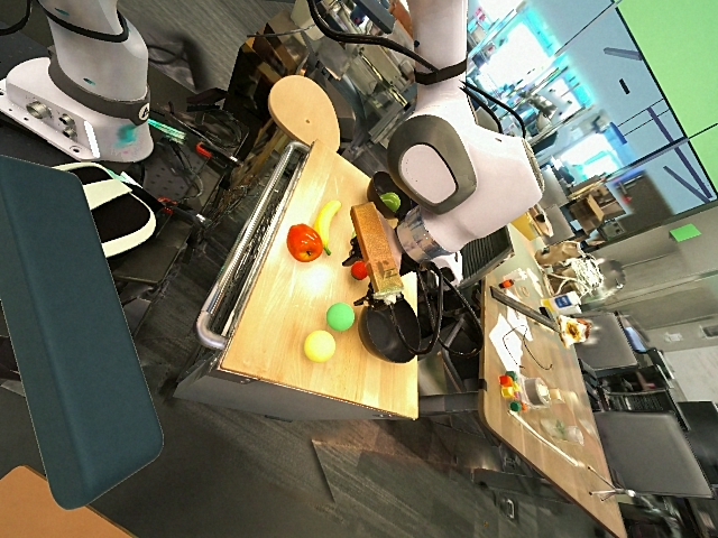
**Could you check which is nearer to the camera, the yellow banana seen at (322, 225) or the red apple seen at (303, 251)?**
The red apple

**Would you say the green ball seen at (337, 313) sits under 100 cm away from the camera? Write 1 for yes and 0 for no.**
1

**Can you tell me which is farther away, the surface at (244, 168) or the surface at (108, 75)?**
The surface at (244, 168)

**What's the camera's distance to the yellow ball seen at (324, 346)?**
About 47.3 cm

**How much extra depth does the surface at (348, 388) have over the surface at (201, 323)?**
About 9.2 cm

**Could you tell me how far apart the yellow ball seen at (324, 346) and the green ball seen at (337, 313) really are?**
About 7.8 cm

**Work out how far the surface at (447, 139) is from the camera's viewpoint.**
About 26.4 cm

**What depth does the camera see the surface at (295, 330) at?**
About 51.3 cm

